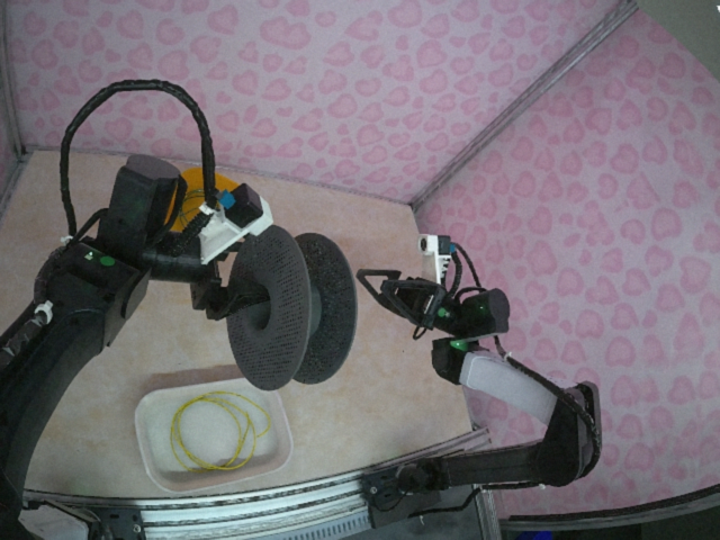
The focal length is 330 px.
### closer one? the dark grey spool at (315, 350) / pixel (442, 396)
The dark grey spool at (315, 350)

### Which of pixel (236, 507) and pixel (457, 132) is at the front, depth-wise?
Pixel (236, 507)

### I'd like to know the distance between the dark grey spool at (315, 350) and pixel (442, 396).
19.9 inches

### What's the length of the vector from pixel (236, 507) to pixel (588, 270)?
33.2 inches

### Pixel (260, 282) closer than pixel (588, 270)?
Yep

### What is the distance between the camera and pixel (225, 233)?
13.0 inches

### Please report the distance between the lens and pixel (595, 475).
20.4 inches

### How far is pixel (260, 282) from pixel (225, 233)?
3.1 inches

